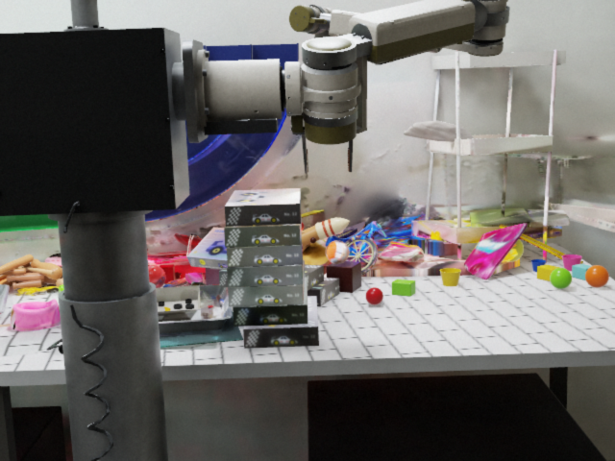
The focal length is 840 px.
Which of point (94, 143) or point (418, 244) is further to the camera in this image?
point (418, 244)

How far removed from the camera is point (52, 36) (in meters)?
1.229

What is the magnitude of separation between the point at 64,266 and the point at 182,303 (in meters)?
0.740

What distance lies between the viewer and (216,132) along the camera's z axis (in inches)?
51.29

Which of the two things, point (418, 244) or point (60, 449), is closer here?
point (60, 449)

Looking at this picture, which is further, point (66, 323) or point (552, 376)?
point (552, 376)

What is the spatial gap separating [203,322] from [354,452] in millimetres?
457

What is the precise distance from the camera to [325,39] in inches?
51.13

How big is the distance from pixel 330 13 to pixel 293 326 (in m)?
0.628

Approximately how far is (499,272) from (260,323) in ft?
2.751

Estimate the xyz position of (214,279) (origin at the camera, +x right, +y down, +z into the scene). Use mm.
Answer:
(-247, 132, 2242)

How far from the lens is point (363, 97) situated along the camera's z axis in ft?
4.444

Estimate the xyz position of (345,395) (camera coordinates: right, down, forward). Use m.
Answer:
(0.101, 0.440, 2.253)

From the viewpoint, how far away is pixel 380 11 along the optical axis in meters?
1.363

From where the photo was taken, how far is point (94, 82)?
48.86 inches

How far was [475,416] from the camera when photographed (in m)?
2.084

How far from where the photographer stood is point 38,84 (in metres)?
1.241
